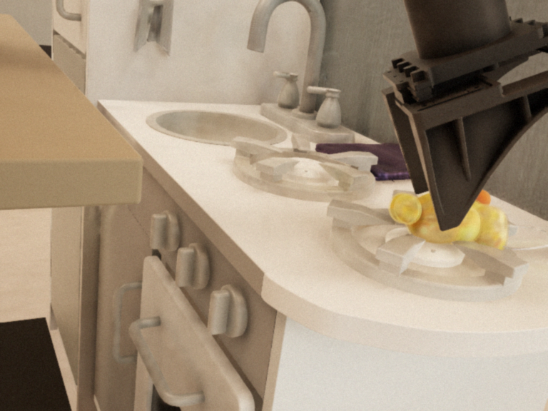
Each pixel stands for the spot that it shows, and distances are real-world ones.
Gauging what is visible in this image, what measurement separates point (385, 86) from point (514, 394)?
37.7 cm

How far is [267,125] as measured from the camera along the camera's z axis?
0.75 meters

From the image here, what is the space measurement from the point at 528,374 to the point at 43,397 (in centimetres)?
75.6

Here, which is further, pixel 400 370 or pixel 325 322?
pixel 400 370

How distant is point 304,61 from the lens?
0.88 meters

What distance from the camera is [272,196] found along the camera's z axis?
0.51 metres

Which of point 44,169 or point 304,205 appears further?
point 304,205

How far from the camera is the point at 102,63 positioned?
751mm

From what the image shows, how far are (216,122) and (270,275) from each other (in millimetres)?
440

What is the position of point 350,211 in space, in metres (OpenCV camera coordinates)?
(0.053, 0.004, 0.426)

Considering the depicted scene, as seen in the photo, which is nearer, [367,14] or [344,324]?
[344,324]

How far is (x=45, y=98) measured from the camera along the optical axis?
1.018 ft

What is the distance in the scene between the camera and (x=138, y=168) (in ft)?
0.78

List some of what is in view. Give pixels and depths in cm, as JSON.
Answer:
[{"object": "tap handle", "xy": [330, 114], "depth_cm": 70.9}, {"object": "sink bowl", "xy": [201, 120], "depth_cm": 77.3}, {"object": "oven knob", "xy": [170, 240], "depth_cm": 53.5}, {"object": "spout", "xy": [318, 26], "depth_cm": 71.7}]

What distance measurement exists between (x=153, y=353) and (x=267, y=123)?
0.32m

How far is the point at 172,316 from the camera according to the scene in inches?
20.76

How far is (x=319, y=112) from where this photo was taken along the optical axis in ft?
2.35

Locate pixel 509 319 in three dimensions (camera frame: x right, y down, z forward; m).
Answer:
(0.137, 0.066, 0.356)
